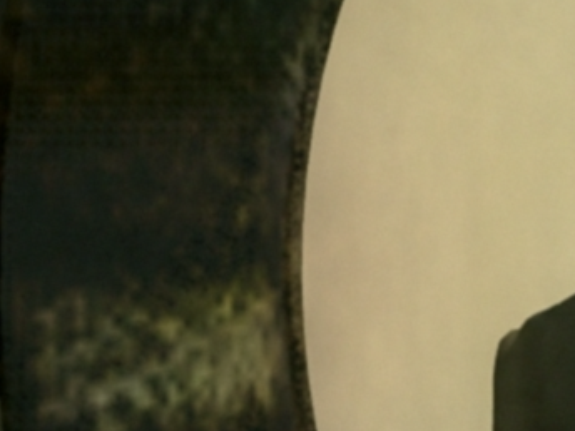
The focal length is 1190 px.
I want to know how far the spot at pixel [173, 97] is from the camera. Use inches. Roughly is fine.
4 in
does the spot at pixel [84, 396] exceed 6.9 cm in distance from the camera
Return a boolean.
True
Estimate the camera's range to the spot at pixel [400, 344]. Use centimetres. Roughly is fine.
13 cm
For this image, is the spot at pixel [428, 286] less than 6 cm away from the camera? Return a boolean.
False
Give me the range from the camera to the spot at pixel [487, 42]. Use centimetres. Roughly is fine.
14 cm
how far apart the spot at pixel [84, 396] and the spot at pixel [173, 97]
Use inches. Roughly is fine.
1 in
